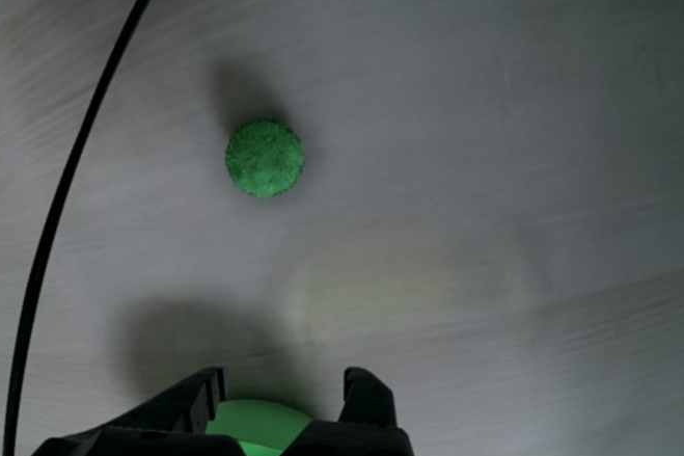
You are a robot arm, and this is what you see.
Measure the width of the green pompom near (254,170) from the image. [cm] No need to be exact. Number only. Answer: 3
